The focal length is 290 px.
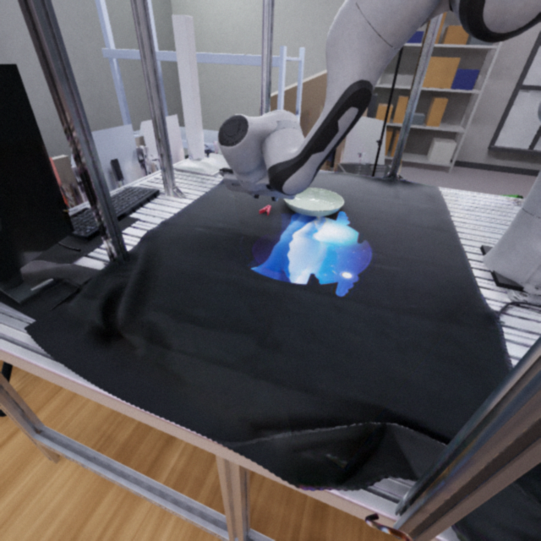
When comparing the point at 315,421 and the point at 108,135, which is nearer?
the point at 315,421

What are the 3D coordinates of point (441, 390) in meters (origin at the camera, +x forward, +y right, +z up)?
(0.438, 0.257, -0.180)

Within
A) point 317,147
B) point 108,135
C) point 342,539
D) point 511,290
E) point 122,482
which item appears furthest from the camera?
point 108,135

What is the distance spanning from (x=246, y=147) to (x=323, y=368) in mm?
443

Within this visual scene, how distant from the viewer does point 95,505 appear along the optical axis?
90.6cm

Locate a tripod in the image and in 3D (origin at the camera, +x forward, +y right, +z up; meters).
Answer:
[374, 167], at (2.502, 0.897, 0.882)

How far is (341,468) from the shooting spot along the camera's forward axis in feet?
1.072

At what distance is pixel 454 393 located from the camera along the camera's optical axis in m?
0.434

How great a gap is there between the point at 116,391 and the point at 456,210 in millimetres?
1105

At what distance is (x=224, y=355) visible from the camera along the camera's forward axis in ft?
1.554

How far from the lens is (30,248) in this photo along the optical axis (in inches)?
22.59

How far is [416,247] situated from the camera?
785 millimetres

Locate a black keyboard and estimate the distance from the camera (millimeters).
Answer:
[123, 202], 906 millimeters

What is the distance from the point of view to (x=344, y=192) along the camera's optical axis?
1103mm

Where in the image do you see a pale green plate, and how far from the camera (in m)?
[312,200], 1.021 m

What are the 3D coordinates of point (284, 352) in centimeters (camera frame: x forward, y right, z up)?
(48.3, 2.3, -13.7)

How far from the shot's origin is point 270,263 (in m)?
0.695

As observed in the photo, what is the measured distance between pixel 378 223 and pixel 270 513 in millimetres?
958

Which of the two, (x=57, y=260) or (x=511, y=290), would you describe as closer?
(x=511, y=290)

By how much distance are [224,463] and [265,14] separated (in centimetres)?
123.5
